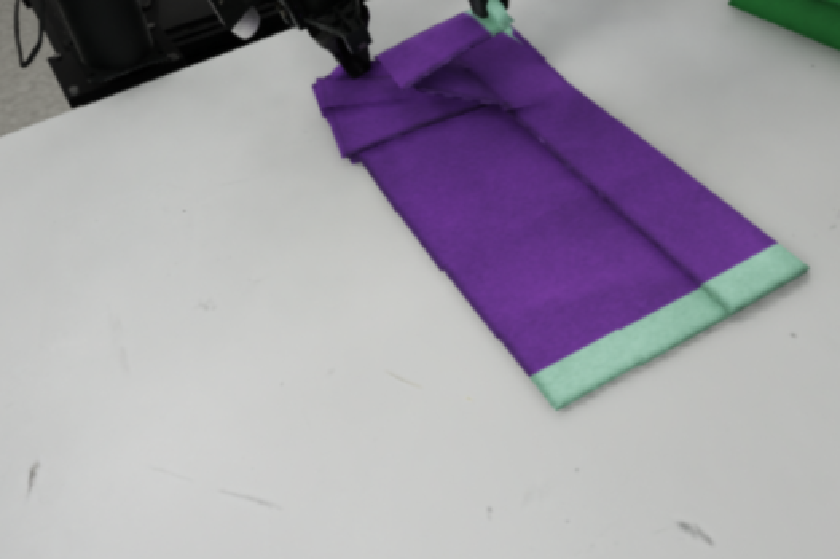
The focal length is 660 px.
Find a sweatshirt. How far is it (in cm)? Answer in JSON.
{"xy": [561, 242], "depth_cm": 50.3}
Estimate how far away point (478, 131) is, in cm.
59.3
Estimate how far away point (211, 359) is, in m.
0.453
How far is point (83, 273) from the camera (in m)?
0.508
